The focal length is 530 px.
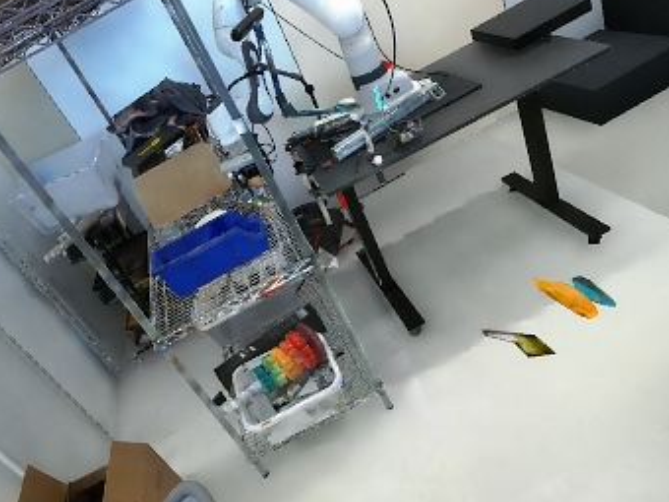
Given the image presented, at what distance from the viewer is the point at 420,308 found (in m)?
2.245

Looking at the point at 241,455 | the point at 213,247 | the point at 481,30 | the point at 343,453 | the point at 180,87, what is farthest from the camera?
the point at 180,87

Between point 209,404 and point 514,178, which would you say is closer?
point 209,404

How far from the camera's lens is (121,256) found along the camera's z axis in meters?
2.615

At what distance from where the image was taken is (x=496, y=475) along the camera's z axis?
1611 mm

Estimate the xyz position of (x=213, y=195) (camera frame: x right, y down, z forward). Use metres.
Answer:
(-0.502, -0.226, 2.120)

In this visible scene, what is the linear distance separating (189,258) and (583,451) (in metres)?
1.237

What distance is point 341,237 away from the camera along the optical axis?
2.872 metres

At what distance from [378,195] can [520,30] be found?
4.134 feet

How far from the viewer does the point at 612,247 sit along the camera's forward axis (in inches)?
83.66

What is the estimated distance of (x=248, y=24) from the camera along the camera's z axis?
1.365 meters

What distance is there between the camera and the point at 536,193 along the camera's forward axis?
2.434 m

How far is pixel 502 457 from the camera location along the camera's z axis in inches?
64.79

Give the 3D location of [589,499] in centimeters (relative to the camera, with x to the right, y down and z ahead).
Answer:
(65.0, 64.2, 148.5)

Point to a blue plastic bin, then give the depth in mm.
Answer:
(239, 247), 1589 mm

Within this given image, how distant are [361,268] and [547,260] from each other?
0.814m

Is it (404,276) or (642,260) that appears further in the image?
(404,276)

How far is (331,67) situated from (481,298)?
1388mm
